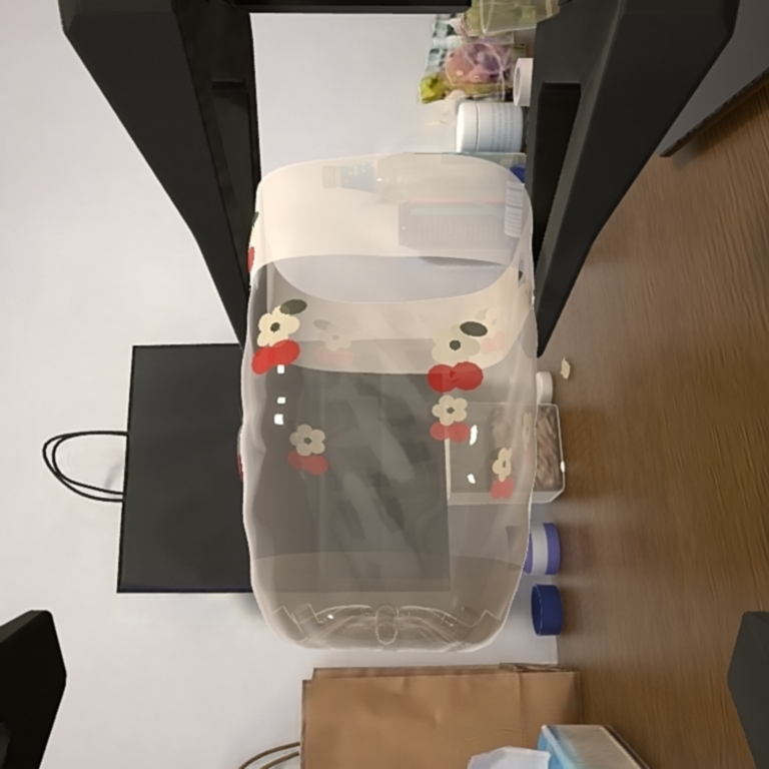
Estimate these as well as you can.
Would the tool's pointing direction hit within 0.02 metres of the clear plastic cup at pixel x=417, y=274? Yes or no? No
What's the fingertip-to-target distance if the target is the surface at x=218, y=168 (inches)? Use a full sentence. From the fingertips, the distance to the surface at x=218, y=168 comes to 3.5 inches.
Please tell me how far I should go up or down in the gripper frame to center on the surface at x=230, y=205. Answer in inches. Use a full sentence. In the tool frame, the vertical correction needed to align with the surface at x=230, y=205 is 2.1 inches up.
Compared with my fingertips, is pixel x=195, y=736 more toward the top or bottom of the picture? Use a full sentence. Pixel x=195, y=736 is nearer the bottom of the picture than the fingertips.
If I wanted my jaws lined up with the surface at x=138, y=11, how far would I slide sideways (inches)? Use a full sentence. Relative to the jaws, the side-to-side position of the surface at x=138, y=11 is 1.6 inches to the left.
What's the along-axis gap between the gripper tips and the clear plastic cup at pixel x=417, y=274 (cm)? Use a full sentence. Along the gripper's pointing direction, the clear plastic cup at pixel x=417, y=274 lies ahead of the fingertips by 5.5 centimetres.
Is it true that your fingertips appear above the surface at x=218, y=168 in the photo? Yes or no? No.
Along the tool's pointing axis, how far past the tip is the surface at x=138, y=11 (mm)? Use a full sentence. The forward offset of the surface at x=138, y=11 from the gripper's fingertips along the approach axis is 44 millimetres.
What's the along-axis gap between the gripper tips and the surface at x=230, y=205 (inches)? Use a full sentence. Along the gripper's pointing direction, the surface at x=230, y=205 lies ahead of the fingertips by 2.4 inches.
